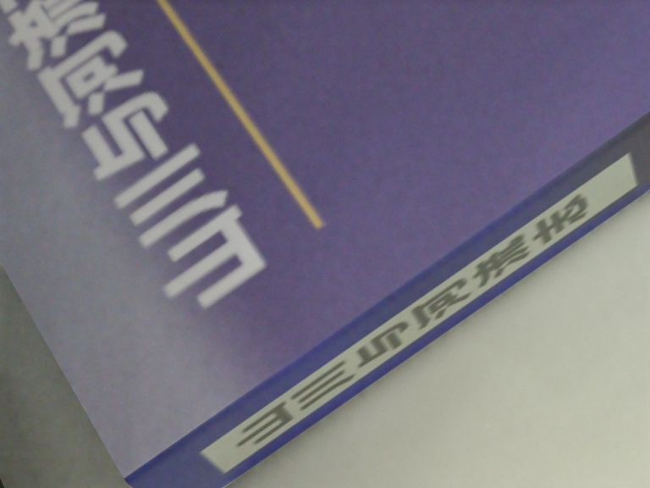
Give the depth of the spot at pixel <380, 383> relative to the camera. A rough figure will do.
The spot at pixel <380, 383> lies at roughly 0.43 meters from the camera.
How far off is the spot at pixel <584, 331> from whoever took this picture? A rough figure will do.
Seen from the camera, the spot at pixel <584, 331> lies at a depth of 0.42 meters.
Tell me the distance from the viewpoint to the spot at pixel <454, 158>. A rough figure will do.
The distance between the lens and the spot at pixel <454, 158> is 0.40 meters.
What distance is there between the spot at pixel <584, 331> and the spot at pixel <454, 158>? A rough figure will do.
As the crow flies, the spot at pixel <584, 331> to the spot at pixel <454, 158> is 0.05 meters.
